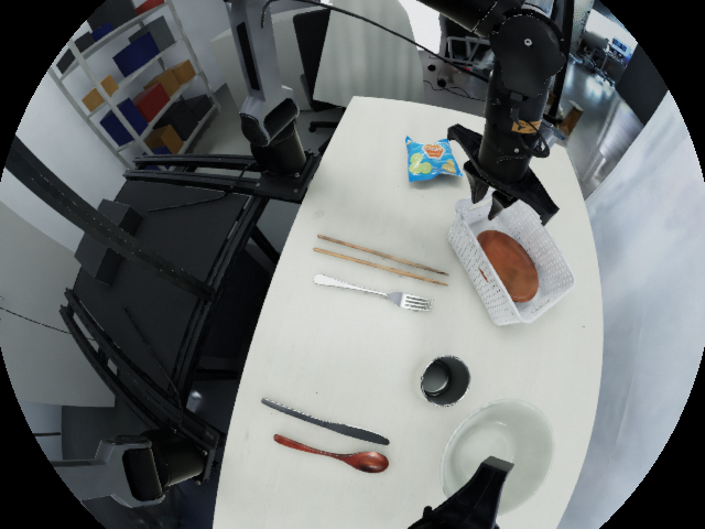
Seen from the camera, the white basket @ (497,303) lies at a depth of 33 cm.
The distance from the camera to the metal table knife @ (349,429) is 32 cm.
Seen from the camera, the metal fork @ (397,297) lies at a depth of 39 cm.
